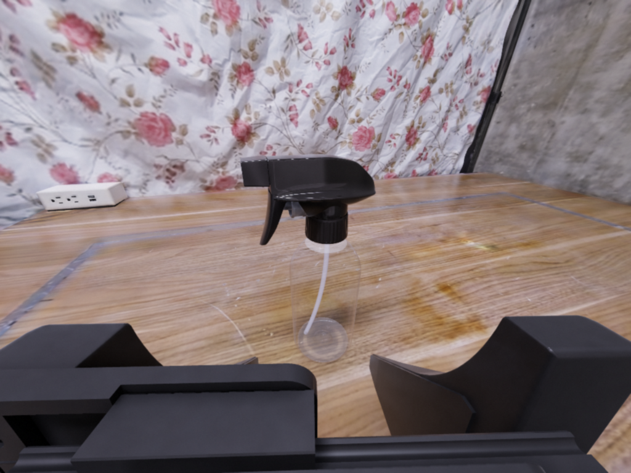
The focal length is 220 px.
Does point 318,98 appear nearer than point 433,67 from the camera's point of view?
Yes

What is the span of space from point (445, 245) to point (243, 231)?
388 millimetres

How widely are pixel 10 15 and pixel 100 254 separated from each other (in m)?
0.468

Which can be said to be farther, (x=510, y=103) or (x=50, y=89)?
(x=510, y=103)

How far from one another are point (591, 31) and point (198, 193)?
48.64 inches

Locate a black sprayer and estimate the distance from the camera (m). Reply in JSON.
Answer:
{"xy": [326, 221], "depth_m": 0.147}

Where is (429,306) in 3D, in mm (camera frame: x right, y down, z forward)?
(142, 87, 271)

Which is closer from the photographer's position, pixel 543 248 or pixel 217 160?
pixel 543 248

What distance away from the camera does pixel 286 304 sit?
27.2 centimetres

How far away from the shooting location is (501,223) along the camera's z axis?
19.02 inches

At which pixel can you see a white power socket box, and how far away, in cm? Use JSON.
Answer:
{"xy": [75, 191], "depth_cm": 52.2}

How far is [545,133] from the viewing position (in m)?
0.754

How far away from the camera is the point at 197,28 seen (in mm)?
471

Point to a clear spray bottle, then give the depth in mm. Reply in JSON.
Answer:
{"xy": [328, 291], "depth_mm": 158}

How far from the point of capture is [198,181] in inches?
25.44

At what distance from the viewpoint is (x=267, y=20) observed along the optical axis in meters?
0.520

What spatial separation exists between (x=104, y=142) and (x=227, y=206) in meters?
0.333

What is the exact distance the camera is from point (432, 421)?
0.075m

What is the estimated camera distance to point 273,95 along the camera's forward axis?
1.956 feet

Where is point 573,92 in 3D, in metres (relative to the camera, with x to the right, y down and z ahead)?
(0.799, -0.446, 0.677)
